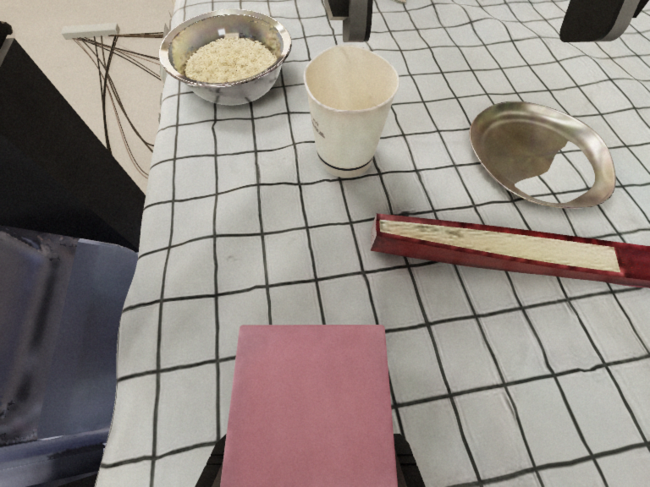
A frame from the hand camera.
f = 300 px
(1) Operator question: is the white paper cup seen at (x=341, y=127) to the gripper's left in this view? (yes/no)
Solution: no
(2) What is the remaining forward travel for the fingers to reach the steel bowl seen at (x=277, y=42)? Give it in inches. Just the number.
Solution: 9.4
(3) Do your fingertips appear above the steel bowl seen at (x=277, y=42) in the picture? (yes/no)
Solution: no
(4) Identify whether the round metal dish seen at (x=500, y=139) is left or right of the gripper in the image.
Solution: right
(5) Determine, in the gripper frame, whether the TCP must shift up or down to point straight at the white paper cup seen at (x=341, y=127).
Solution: up
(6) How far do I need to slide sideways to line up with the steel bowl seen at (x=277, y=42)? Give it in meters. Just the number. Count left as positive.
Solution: 0.048
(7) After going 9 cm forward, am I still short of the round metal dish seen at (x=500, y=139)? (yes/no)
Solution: yes
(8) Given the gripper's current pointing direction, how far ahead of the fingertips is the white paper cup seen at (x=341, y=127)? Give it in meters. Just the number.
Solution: 0.118
